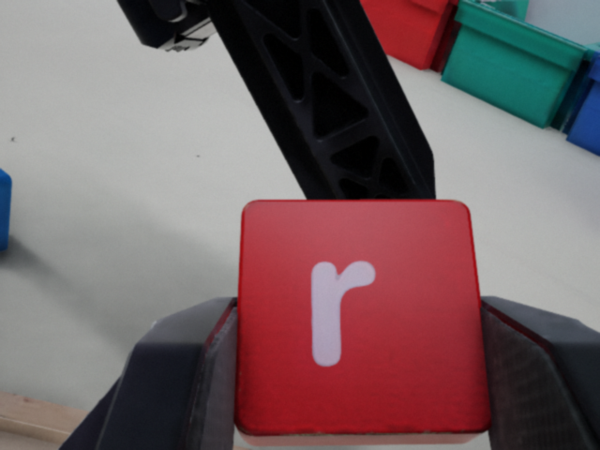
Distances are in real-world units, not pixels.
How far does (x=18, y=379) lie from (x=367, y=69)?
142mm

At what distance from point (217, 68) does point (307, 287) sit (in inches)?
16.55

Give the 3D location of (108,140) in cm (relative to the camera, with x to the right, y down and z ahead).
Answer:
(-9.9, -4.4, 35.3)

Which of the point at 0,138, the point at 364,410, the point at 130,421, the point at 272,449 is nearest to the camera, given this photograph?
the point at 130,421

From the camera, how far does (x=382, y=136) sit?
0.455 feet

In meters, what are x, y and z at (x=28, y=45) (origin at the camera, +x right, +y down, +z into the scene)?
(-0.171, -0.113, 0.432)

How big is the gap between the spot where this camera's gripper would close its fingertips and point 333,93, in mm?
62

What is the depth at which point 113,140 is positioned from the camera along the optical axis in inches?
13.96

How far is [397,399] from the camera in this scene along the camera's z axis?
85mm

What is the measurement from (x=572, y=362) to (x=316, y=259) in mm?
38

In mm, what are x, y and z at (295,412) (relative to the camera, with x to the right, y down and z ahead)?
(-1, 23, 84)

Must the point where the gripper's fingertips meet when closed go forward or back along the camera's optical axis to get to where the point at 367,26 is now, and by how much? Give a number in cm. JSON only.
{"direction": "forward", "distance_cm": 4.4}

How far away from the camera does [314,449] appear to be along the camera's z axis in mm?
215

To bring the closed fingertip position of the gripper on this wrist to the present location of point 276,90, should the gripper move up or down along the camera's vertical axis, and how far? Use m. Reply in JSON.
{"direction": "up", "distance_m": 0.040}

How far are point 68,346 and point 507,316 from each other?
17.7cm

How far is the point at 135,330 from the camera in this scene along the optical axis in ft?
0.783

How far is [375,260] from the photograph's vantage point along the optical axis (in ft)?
0.304

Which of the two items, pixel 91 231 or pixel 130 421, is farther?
pixel 91 231

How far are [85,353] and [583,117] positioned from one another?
1.518ft

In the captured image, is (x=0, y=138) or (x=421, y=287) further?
(x=0, y=138)

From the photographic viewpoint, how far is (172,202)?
1.041 ft

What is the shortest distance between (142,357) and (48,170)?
270 millimetres

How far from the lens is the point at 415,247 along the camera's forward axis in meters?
0.094

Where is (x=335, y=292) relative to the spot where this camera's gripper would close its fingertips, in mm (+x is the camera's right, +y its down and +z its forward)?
(-3, -3, -6)

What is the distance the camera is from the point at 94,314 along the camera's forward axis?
0.240m

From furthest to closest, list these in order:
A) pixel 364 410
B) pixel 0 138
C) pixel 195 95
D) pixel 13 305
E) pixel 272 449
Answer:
pixel 195 95, pixel 0 138, pixel 13 305, pixel 272 449, pixel 364 410

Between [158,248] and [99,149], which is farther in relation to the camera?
[99,149]
